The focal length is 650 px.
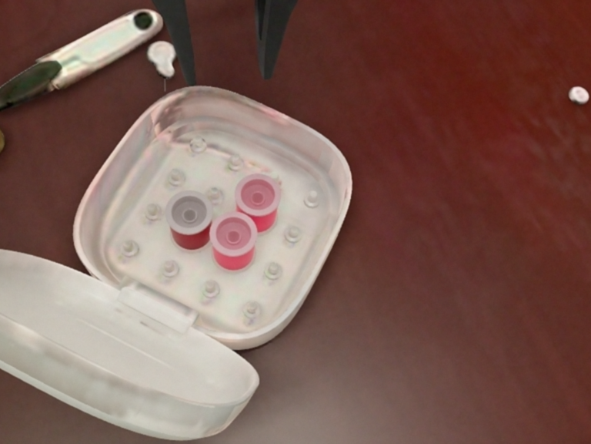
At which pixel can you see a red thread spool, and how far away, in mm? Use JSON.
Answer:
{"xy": [192, 233], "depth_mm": 308}

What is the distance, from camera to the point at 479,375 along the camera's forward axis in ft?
1.063

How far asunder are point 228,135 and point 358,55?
3.83 inches

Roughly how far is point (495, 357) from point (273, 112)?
168 millimetres

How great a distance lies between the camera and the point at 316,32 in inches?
15.65

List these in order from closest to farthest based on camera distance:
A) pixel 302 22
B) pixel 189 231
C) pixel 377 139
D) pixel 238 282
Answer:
pixel 189 231 → pixel 238 282 → pixel 377 139 → pixel 302 22

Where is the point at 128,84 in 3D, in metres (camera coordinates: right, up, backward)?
(-0.094, 0.078, -0.372)

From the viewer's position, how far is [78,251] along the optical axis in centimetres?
29.8

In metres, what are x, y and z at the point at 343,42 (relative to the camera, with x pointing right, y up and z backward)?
(0.029, 0.109, -0.396)

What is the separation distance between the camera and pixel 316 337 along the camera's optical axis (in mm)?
324

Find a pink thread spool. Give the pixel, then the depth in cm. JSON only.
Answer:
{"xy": [265, 202], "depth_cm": 32.3}

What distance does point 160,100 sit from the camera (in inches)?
13.09

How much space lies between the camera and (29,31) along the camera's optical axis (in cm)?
38.0

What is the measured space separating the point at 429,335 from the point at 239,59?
192 mm

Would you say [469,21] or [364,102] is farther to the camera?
[469,21]

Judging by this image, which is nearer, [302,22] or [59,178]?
[59,178]

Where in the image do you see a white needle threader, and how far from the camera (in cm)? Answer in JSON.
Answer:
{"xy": [161, 59], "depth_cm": 37.7}

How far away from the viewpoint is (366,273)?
34.0 cm

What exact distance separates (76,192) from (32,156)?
3.2 centimetres

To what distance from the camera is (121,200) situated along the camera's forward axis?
33.7 cm
